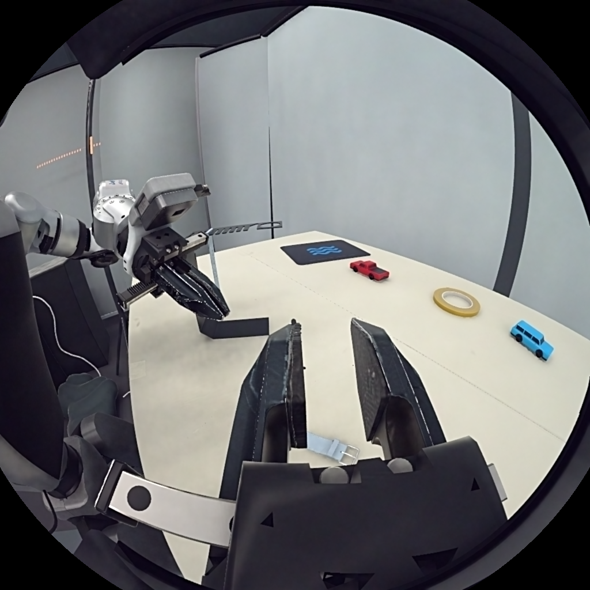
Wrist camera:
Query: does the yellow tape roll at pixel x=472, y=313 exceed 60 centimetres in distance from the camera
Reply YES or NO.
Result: NO
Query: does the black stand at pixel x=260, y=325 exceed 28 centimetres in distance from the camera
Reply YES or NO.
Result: YES
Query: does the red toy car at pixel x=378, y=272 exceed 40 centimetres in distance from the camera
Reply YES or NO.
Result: YES
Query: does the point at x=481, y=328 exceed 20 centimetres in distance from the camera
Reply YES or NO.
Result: YES
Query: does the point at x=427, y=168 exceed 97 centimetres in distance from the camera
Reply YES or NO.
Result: NO
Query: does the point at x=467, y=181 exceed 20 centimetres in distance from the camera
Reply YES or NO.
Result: YES
